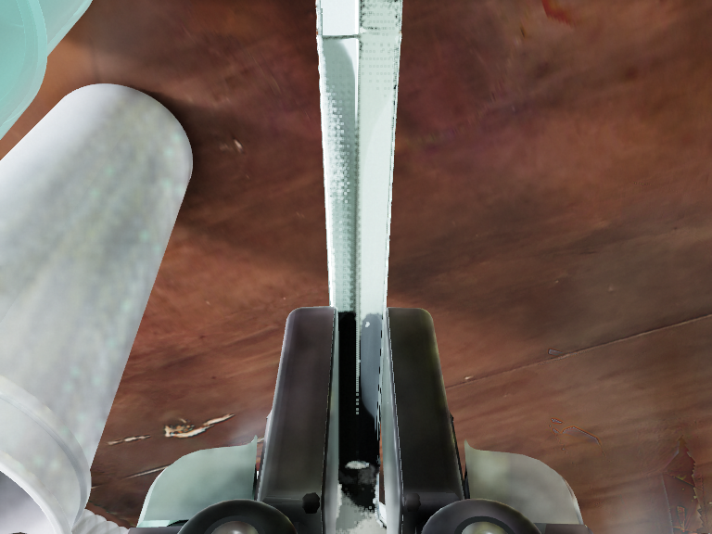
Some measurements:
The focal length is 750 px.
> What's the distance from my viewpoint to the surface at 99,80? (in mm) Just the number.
335
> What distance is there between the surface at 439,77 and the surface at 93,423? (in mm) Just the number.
200
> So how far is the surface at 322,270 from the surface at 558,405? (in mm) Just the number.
168
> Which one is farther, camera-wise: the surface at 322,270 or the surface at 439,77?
surface at 322,270
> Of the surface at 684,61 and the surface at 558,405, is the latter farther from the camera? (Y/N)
Y.
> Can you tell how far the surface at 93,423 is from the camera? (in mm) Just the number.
224
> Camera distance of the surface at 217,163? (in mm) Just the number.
358
